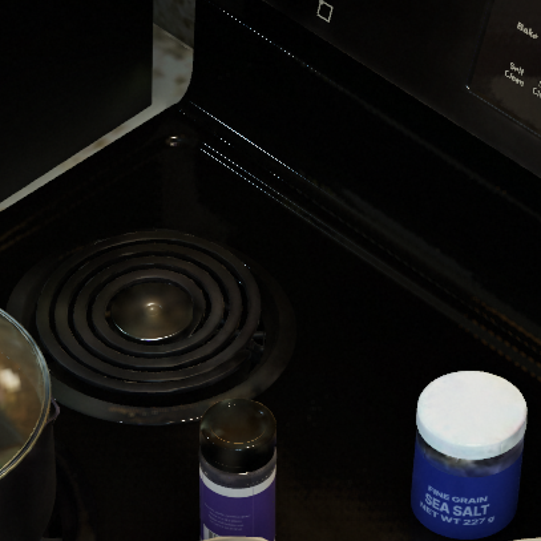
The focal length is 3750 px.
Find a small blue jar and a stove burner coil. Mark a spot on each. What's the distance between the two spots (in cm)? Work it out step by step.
Small blue jar: at (487, 509), depth: about 225.5 cm
Stove burner coil: at (148, 323), depth: about 239.3 cm
Gap in the image plane: about 23.6 cm
Depth gap = 239.3 - 225.5 = 13.8 cm
Distance = sqrt(gap in the image plane^2 + depth gap^2) = sqrt(23.6^2 + 13.8^2) = 27.3 cm
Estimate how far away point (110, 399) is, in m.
2.415
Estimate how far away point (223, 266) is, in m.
2.458
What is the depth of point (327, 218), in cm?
247.1
